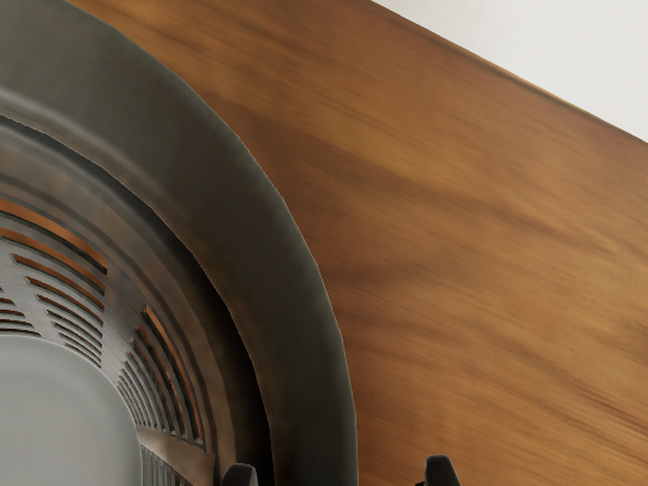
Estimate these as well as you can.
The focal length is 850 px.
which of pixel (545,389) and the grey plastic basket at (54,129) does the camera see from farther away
Pixel (545,389).
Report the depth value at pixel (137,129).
115 mm.
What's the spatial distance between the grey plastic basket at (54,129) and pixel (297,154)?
297 mm.
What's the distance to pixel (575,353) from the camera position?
419 mm.
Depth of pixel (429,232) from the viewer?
415 mm.
